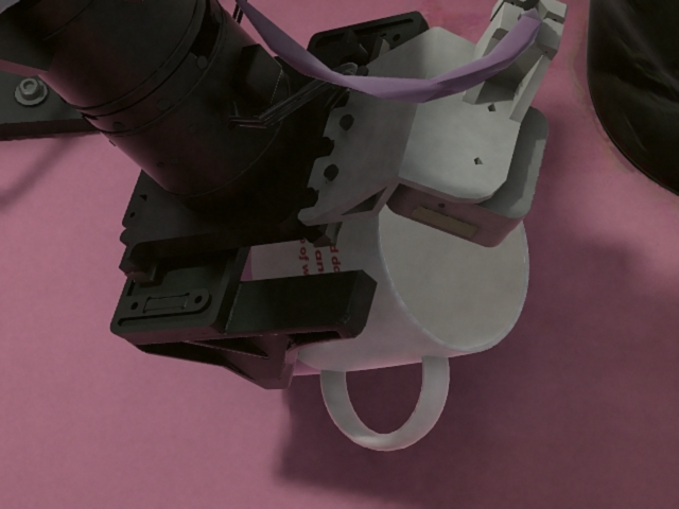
please estimate depth for pixel (436, 36) Approximately 19.5 in.
is pixel (594, 224) behind pixel (520, 113) depth-wise Yes.
How far back from the lens is pixel (351, 253)? Approximately 21.6 in.
For the log: distance between pixel (451, 487) and pixel (594, 224)? Approximately 5.6 in.
Is pixel (451, 487) further away from the camera than pixel (296, 29)? No.
What depth does the camera see pixel (38, 445) at? Approximately 26.0 in.
